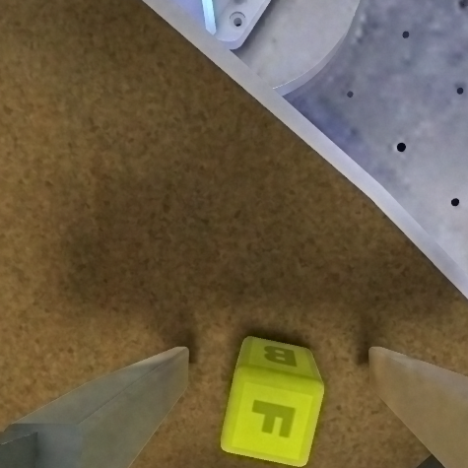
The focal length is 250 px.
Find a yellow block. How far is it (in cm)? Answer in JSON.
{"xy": [272, 393], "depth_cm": 9.0}
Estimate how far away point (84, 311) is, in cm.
12.4
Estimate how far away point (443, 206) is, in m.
0.318
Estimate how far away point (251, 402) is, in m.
0.090
